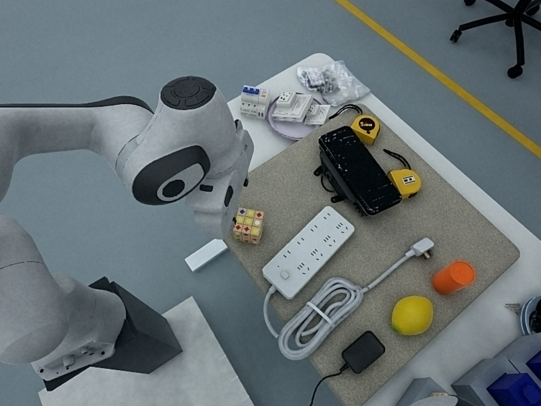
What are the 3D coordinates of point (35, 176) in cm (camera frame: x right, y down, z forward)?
(-112.7, -12.6, 178.3)

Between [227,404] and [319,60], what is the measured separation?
1.196 m

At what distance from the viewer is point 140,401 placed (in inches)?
51.99

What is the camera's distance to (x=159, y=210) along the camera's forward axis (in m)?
1.713

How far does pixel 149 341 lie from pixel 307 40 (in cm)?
187.1

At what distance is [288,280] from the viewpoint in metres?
0.770

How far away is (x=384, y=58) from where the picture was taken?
2.156 metres

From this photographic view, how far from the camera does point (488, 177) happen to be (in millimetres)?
1814

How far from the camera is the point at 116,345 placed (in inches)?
33.68

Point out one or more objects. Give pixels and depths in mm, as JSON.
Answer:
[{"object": "white coiled power cord", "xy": [323, 330], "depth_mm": 737}, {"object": "black box", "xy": [350, 169], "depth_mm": 854}, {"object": "blue block", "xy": [520, 386], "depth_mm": 630}, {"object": "black power adapter", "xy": [359, 354], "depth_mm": 704}, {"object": "yellow lemon", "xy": [413, 310], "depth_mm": 713}]

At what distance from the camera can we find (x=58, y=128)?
46.7 centimetres

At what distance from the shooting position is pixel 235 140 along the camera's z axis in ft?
1.811

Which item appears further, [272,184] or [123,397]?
[123,397]

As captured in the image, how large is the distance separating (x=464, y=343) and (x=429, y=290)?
0.132 m

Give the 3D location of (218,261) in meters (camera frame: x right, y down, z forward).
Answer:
(-0.224, 0.251, 1.610)

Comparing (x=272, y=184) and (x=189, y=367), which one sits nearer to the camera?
(x=272, y=184)

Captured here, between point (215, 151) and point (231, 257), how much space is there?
3.766ft

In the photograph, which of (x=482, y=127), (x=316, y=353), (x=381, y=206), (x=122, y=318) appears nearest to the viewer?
(x=316, y=353)
